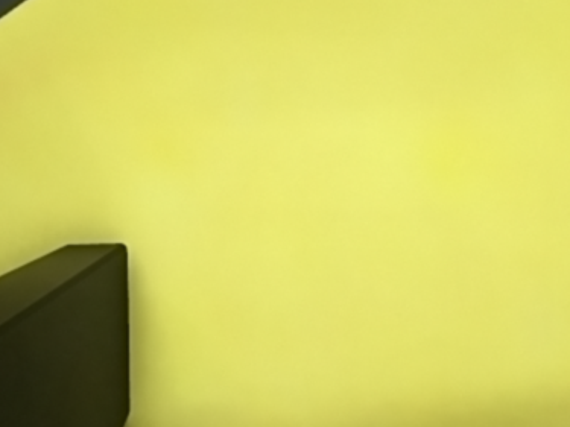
<question>Depth reading at the surface at x=204, y=29? In cm, please. Number only.</question>
<answer>9.4</answer>
<question>Tell me if the surface at x=564, y=47 is nearer to the camera than 20cm. Return a boolean.</question>
<answer>True</answer>
<question>What is the distance between the camera and the surface at x=64, y=327? In cm, please. Number only.</question>
<answer>8.8</answer>
<question>How much distance separates the camera from the surface at x=496, y=268? In cm, please. Number only.</question>
<answer>9.2</answer>
<question>Give me the depth of the surface at x=435, y=169. In cm, please. Number only.</question>
<answer>9.2</answer>
